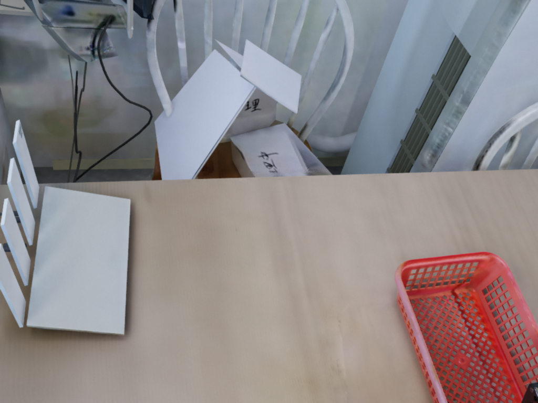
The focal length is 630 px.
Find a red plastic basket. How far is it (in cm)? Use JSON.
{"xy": [485, 277], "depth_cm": 97.7}
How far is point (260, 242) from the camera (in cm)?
99.6
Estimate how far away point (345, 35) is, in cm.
131.3
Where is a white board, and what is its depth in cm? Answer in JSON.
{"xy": [189, 119], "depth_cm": 133.0}
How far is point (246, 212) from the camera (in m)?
1.03
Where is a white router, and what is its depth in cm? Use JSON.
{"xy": [83, 244], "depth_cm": 90.7}
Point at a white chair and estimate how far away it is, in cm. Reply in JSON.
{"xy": [349, 51], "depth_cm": 133.2}
